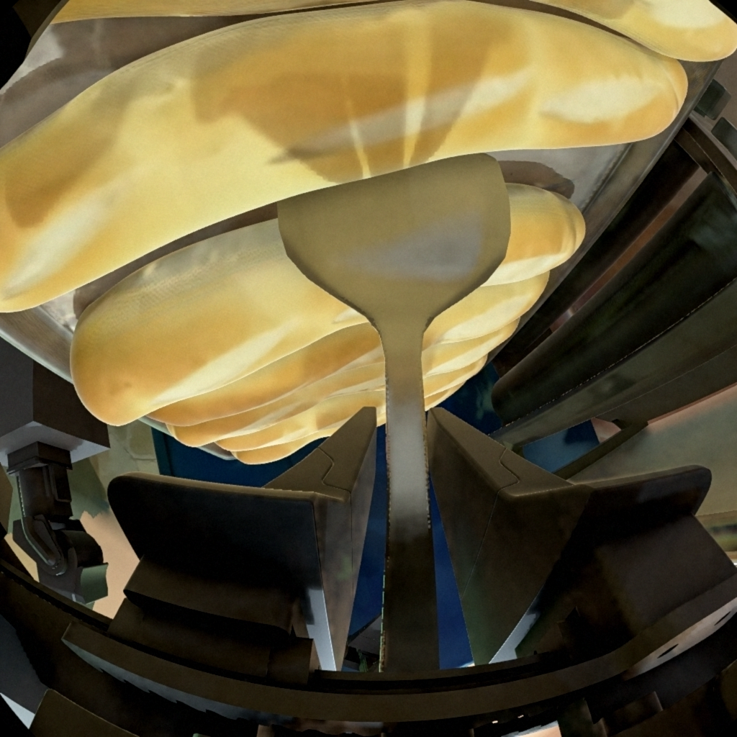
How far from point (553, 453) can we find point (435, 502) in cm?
26.5

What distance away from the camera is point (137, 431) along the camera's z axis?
157.2 centimetres

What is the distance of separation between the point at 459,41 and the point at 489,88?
0.018 meters

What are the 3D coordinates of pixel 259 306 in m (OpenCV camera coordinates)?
(-0.049, -0.028, 0.151)

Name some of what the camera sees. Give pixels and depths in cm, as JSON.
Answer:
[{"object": "golden baguette", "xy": [266, 105], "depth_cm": 7.0}, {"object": "metal spatula", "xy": [365, 230], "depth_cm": 12.9}]

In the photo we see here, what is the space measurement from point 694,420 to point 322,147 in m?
0.546

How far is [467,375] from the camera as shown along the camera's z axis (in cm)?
41.5

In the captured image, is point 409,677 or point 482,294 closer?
point 409,677

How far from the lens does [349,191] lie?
0.427 ft

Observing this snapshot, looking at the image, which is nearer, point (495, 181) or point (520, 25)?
point (520, 25)

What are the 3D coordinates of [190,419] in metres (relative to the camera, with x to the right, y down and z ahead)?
(-0.124, 0.035, 0.220)

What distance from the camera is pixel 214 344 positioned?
14.7 centimetres

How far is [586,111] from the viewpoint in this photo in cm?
9.4

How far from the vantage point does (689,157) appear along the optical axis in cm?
17.4

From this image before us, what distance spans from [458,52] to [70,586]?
451 millimetres

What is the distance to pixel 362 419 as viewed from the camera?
9.3 cm

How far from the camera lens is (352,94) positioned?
0.240 ft

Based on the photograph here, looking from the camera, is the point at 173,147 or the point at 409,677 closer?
the point at 409,677
